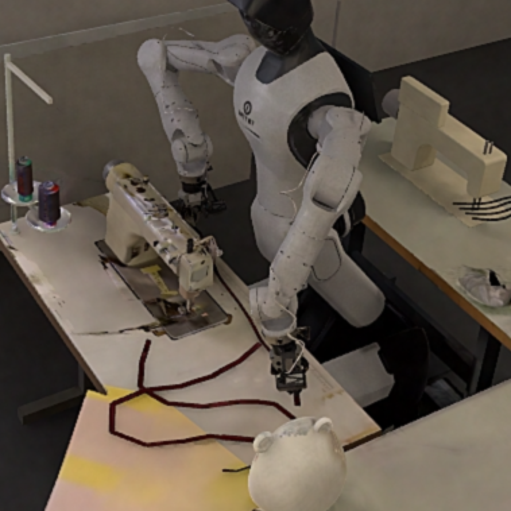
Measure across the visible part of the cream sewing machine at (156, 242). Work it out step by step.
Real span: about 53.3 cm
Edge pixels: (106, 180), (219, 321)
Span in pixels = sqrt((219 - 106)^2 + (321 - 180)^2) = 181 px
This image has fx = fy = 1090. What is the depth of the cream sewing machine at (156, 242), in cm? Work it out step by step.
Depth = focal length * real span / span in pixels = 1090 * 53.3 / 181 = 321.0 cm
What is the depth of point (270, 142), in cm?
283.3
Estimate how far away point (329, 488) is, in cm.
226.8
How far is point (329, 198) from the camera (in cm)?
243.5
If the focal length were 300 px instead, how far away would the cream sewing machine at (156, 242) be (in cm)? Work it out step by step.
Depth = focal length * real span / span in pixels = 300 * 53.3 / 181 = 88.3 cm
